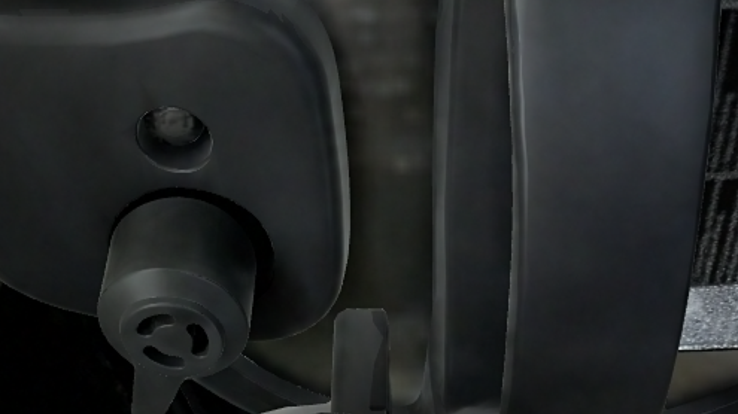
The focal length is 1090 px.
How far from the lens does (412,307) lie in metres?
0.233

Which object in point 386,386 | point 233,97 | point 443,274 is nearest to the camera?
point 386,386

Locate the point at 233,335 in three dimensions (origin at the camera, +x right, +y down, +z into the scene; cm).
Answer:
(-2.5, 2.3, 19.7)

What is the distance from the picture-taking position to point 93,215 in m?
0.208

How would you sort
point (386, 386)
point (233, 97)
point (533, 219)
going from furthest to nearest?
1. point (233, 97)
2. point (533, 219)
3. point (386, 386)

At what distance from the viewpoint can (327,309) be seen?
0.221 metres

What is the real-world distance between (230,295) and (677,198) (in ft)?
0.263

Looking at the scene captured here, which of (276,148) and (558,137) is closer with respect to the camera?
(558,137)

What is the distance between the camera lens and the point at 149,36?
7.20 inches

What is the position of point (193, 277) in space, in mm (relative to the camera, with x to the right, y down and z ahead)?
(-31, 12, 189)

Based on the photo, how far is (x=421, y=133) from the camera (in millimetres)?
204

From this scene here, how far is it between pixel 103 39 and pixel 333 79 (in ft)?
0.131

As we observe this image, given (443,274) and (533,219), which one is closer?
(533,219)

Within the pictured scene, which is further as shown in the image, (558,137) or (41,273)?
(41,273)

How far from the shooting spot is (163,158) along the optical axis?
0.657ft

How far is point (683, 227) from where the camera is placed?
0.157 meters

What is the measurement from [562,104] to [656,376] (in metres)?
0.050

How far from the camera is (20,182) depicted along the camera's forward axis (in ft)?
0.679

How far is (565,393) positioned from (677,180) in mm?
41

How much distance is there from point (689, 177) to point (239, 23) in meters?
0.077

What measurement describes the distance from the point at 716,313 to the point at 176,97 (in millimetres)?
127

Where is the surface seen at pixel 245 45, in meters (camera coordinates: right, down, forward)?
(-0.021, -0.027, 0.182)

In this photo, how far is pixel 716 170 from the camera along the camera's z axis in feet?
0.694
